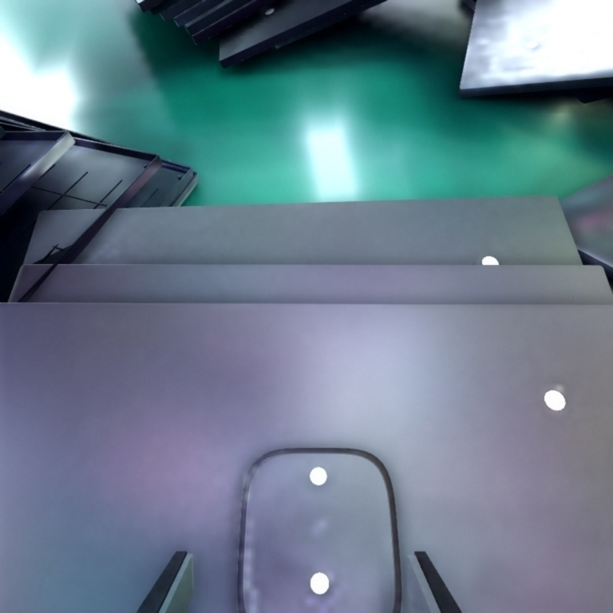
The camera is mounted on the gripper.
[request] Is the spot at (272, 215) or is the spot at (541, 485) the farther one from the camera?
[reply] The spot at (272, 215).
[request] Relative to the spot at (450, 582), how far back does the spot at (235, 209) sit? Answer in cm.
[reply] 12 centimeters.
[request] What's the depth to the spot at (160, 265)? Answer in cm.
[reply] 30 centimeters.
[request] Depth estimate for the spot at (105, 243), please. Answer in cm.
[reply] 32 centimeters.
[request] How much distance lies between the spot at (160, 265) and the spot at (501, 282), point to point? Answer in cm.
[reply] 22 centimeters.
[request] depth of the spot at (501, 282)
Answer in cm.
[reply] 29 centimeters.
